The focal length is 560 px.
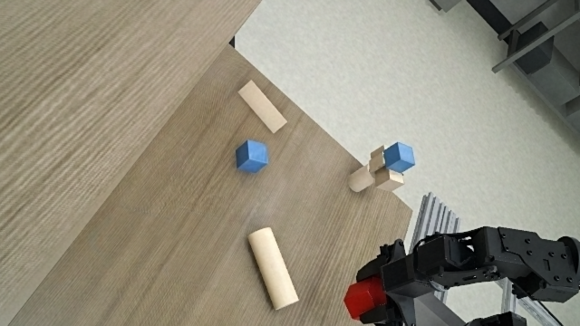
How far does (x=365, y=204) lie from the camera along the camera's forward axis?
865 millimetres

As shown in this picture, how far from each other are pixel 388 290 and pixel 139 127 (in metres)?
0.29

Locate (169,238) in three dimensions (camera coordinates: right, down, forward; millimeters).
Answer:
(-136, 86, 632)

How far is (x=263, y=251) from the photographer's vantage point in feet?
2.21

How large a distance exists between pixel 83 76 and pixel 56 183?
0.359ft

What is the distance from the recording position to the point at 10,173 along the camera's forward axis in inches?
16.33

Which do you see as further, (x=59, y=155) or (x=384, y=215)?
(x=384, y=215)

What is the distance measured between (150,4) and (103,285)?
292mm

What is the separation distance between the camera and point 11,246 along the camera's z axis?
1.286ft

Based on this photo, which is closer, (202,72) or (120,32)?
(120,32)

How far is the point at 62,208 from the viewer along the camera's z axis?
1.400 feet

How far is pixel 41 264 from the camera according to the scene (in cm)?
39.9

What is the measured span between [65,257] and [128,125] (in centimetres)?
15.9

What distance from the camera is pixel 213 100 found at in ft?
2.53

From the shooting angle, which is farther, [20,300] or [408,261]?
[408,261]

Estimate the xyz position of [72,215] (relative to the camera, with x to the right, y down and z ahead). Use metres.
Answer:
(-0.167, 0.041, 0.429)

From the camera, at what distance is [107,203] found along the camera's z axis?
0.61 metres
